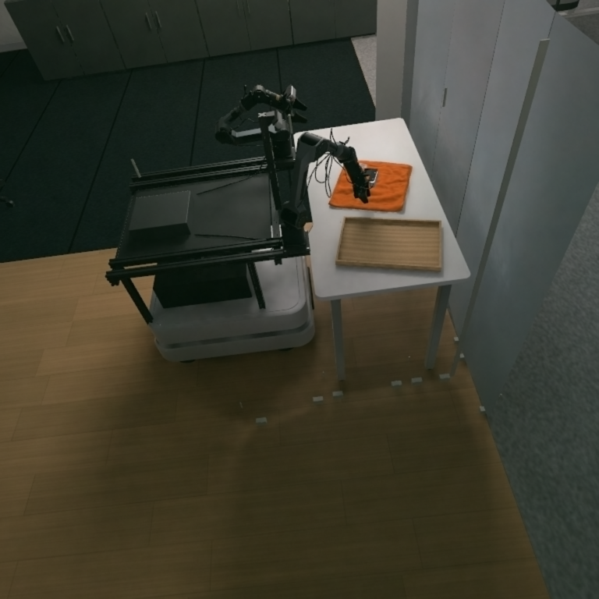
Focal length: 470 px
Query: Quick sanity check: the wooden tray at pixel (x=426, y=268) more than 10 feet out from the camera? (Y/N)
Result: N
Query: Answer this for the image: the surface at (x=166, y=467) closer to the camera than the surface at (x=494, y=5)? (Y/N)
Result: N
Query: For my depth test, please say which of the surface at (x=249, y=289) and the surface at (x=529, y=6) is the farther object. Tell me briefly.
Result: The surface at (x=249, y=289), I'd say.
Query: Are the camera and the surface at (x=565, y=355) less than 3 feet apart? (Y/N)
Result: N
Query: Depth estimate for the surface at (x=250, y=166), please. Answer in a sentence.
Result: That's 7.8 feet.
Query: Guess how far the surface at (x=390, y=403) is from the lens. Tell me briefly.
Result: Approximately 7.5 feet.
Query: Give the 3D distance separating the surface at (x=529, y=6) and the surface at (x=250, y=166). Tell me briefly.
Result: Roughly 4.5 feet.
